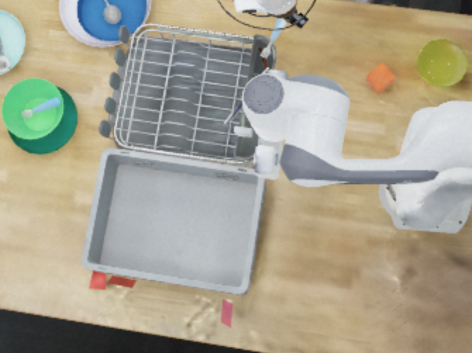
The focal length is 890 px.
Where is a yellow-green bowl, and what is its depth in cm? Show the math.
Pixel: (437, 69)
Edges: (417, 63), (467, 63)
Size in the image = 467 - 417 = 50 px
Actual size ≈ 12.1 cm
Depth = focal length * actual size / size in the image = 890 * 12.1 / 50 = 215.4 cm
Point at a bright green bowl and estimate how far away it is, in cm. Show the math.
Pixel: (30, 93)
Edges: (1, 108), (63, 108)
Size in the image = 63 - 1 = 62 px
Actual size ≈ 15.2 cm
Depth = focal length * actual size / size in the image = 890 * 15.2 / 62 = 218.2 cm
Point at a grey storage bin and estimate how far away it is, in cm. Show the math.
Pixel: (202, 217)
Edges: (91, 207), (258, 233)
Size in the image = sqrt((258 - 91)^2 + (233 - 207)^2) = 169 px
Actual size ≈ 39.9 cm
Depth = focal length * actual size / size in the image = 890 * 39.9 / 169 = 210.1 cm
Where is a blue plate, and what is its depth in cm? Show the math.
Pixel: (128, 6)
Edges: (76, 8), (146, 8)
Size in the image = 146 - 76 = 70 px
Actual size ≈ 18.4 cm
Depth = focal length * actual size / size in the image = 890 * 18.4 / 70 = 233.9 cm
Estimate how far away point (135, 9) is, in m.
2.315
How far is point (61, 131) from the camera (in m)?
2.267
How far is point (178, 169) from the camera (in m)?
2.175
